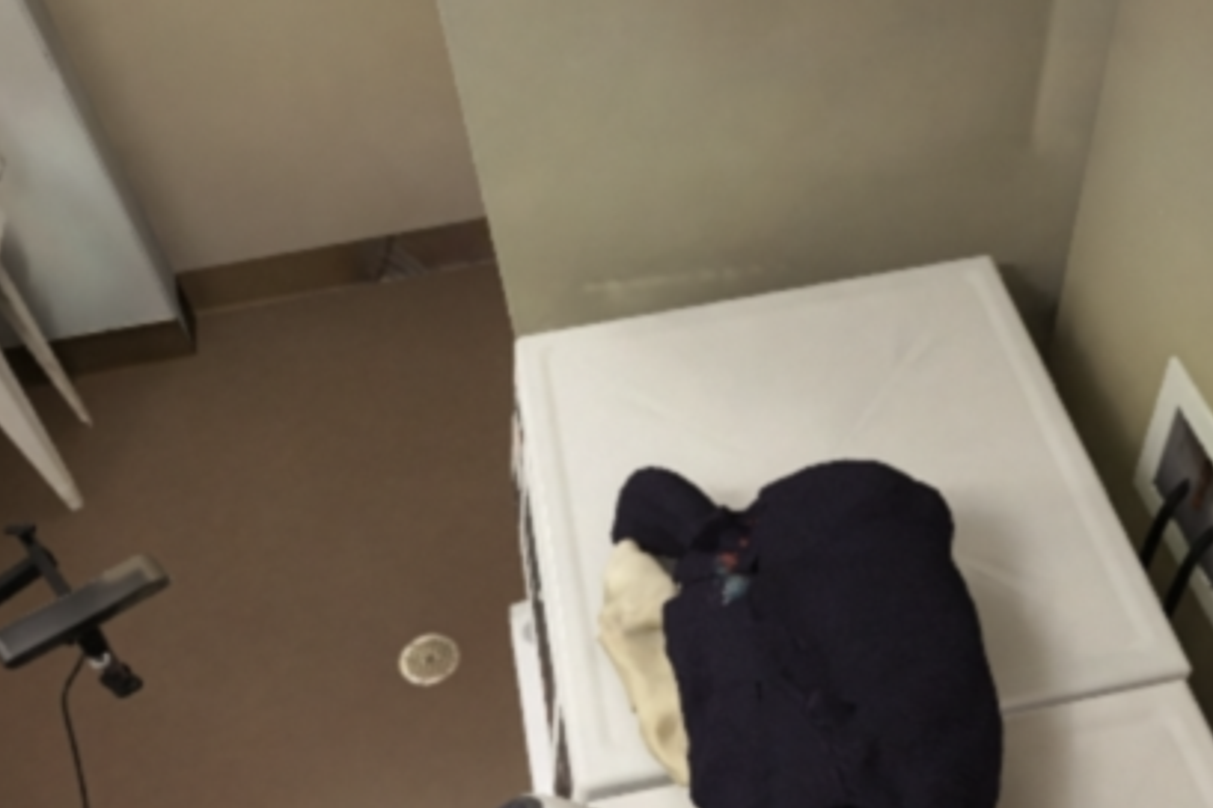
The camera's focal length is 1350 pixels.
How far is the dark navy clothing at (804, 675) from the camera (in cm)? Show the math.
Real size ≈ 29.5 cm
Edges: (681, 709), (981, 629)
Size in pixels = √((981 - 681)² + (709 - 629)²) = 310 px
Distance from the camera = focal length × real size / size in pixels = 1350 × 29.5 / 310 = 128.5 cm
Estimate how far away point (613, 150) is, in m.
1.673
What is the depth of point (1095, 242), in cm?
176.7
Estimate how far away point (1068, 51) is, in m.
1.611
